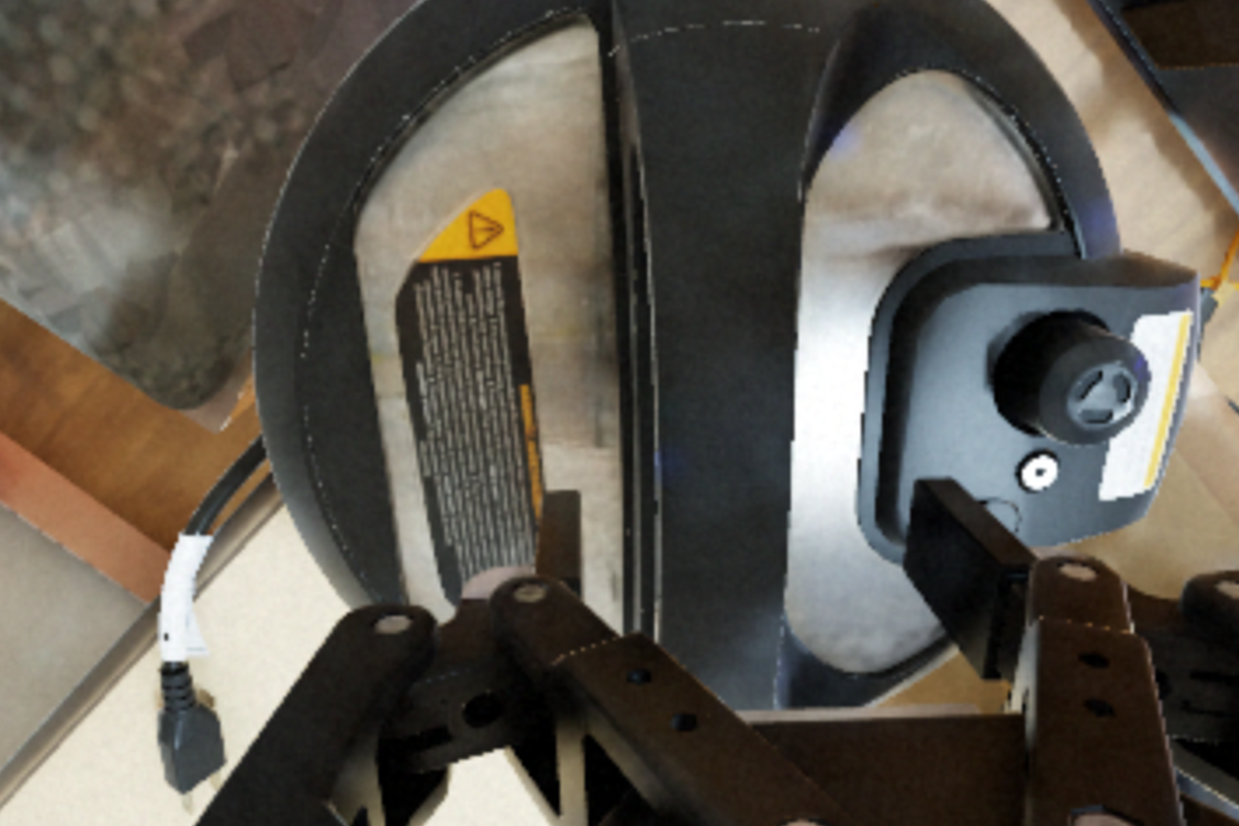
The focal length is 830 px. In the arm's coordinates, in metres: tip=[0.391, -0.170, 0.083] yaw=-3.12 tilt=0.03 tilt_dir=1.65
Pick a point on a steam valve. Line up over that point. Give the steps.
Steam valve: pixel (1076, 397)
Where the gripper would land: (729, 490)
Gap right in the image ≈ 0.086 m
Gap up in the image ≈ 0.011 m
Image right, in the arm's axes = (cos(yaw), sin(yaw)) = (cos(-3.12), sin(-3.12)) = (-1.000, -0.022)
Image up, in the arm's axes = (-sin(yaw), cos(yaw)) = (0.022, -1.000)
Move = gap right * image right + gap up * image up = 0.086 * (-1.000, -0.022) + 0.011 * (0.022, -1.000) = (-0.086, -0.013) m
Goal = tip + move = (0.391, -0.170) + (-0.086, -0.013) = (0.305, -0.183) m
Distance to move = sqrt((-0.086)^2 + (-0.013)^2) = 0.087 m
Already lined up (within 0.02 m)? 0.087 >= 0.02, so no
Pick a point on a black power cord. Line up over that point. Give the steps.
Black power cord: pixel (194, 726)
Where the gripper would land: (729, 490)
Gap right in the image ≈ -0.181 m
Gap up in the image ≈ -0.127 m
Image right, in the arm's axes = (cos(yaw), sin(yaw)) = (cos(-3.12), sin(-3.12)) = (-1.000, -0.022)
Image up, in the arm's axes = (-sin(yaw), cos(yaw)) = (0.022, -1.000)
Move = gap right * image right + gap up * image up = -0.181 * (-1.000, -0.022) + (-0.127) * (0.022, -1.000) = (0.178, 0.131) m
Goal = tip + move = (0.391, -0.170) + (0.178, 0.131) = (0.569, -0.039) m
Distance to move = sqrt(0.178^2 + 0.131^2) = 0.221 m
Already lined up (within 0.02 m)? 0.221 >= 0.02, so no
